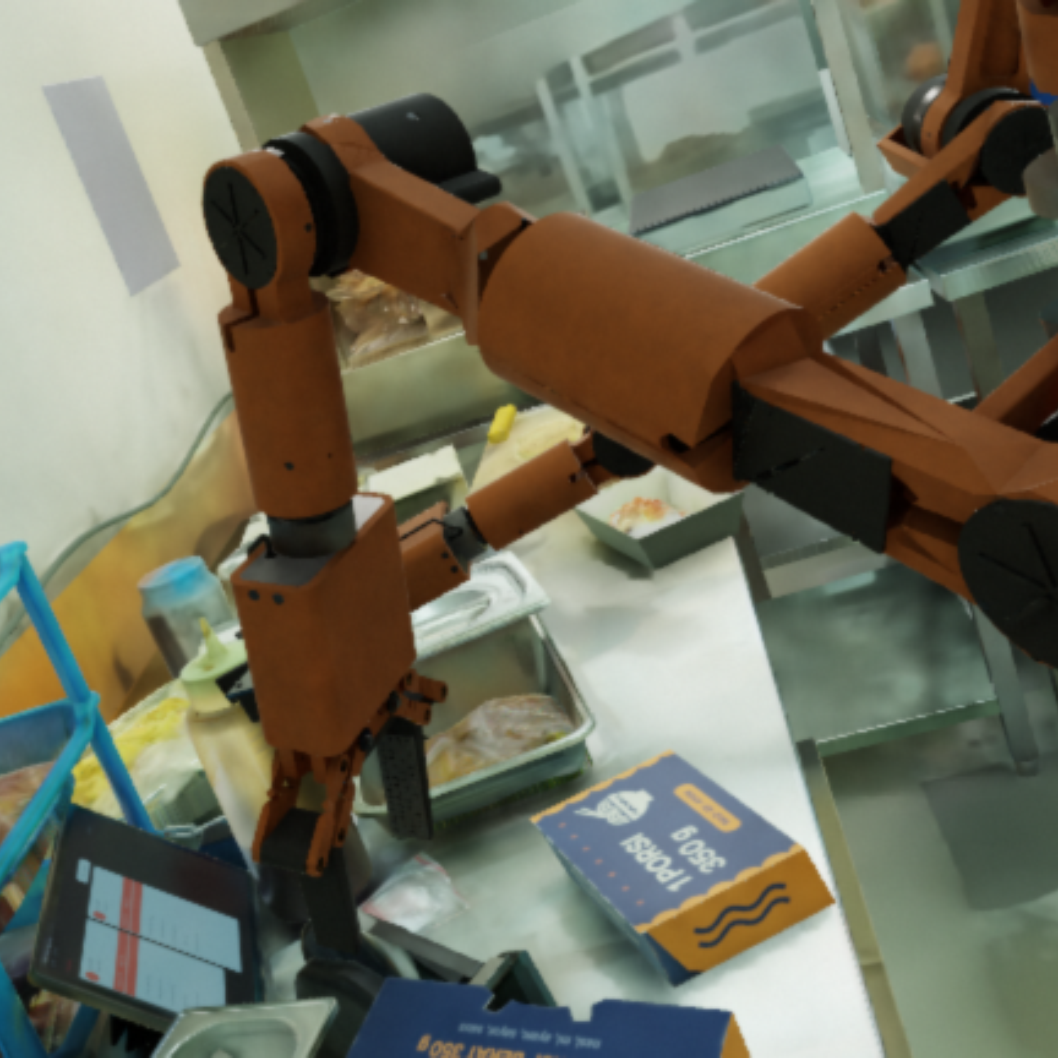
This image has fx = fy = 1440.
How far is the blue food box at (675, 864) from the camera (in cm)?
90.9
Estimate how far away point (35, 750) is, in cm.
115.3
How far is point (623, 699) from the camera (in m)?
1.205
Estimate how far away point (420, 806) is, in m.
0.699
